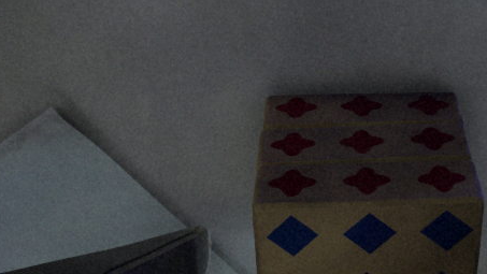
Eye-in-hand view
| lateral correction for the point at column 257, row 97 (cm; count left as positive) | +3.1 |
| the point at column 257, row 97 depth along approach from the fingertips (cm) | 3.1 |
